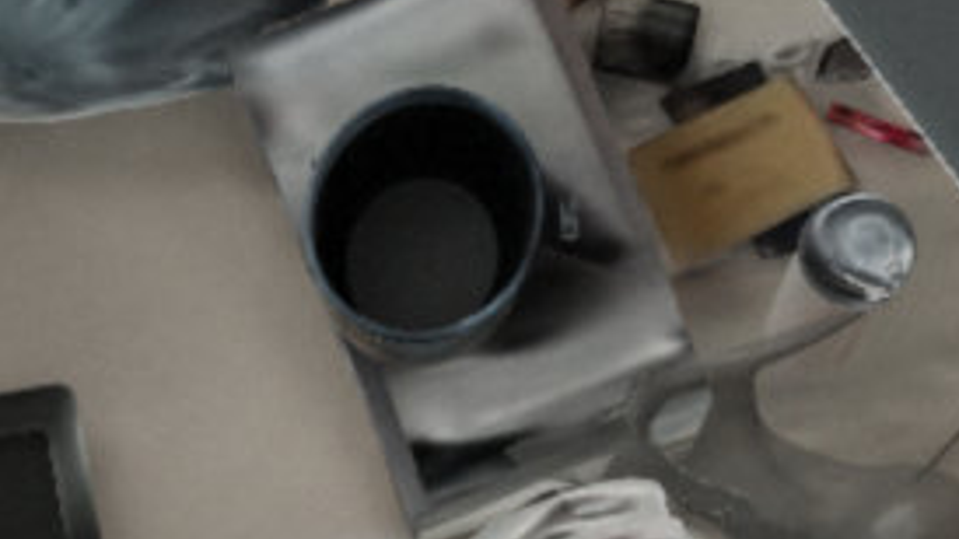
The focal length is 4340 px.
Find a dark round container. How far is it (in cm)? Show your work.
Location: (425, 183)
Endpoints: (357, 348), (481, 98)
Apparent span = √((481 − 357)² + (348 − 98)²) = 279 px
True span ≈ 16.9 cm
Distance from the camera = focal length × true span ÷ apparent span = 4340 × 16.9 ÷ 279 = 262.9 cm
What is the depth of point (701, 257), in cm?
285.3
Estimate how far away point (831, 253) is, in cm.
266.4
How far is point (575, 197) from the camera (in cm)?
272.2
